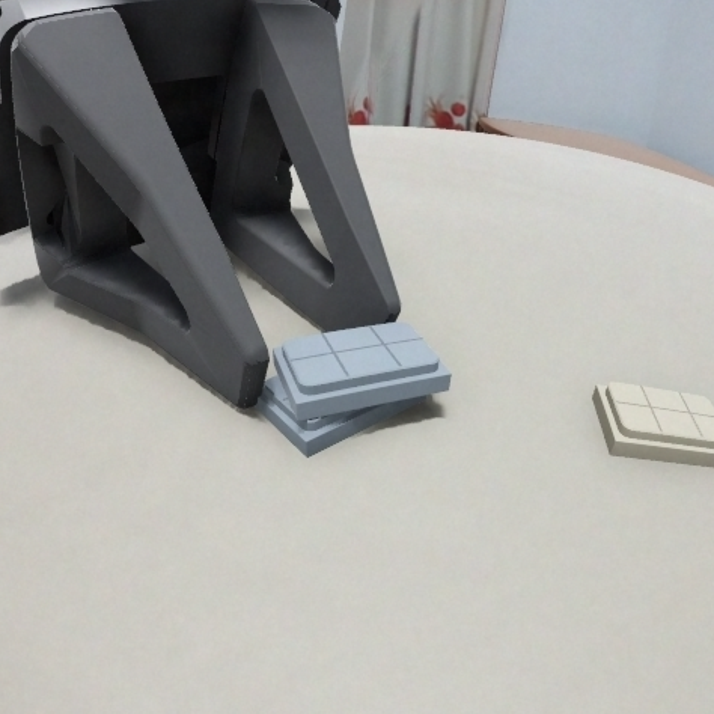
> Find the distance between the blue-grey rectangular block at (347, 365) and the camera. Measure in millimeters.
75
> How much distance separates the camera from point (201, 136) in millimeters?
144
> Okay, point (152, 172) versus point (196, 94): which one's closer to the camera?
point (152, 172)
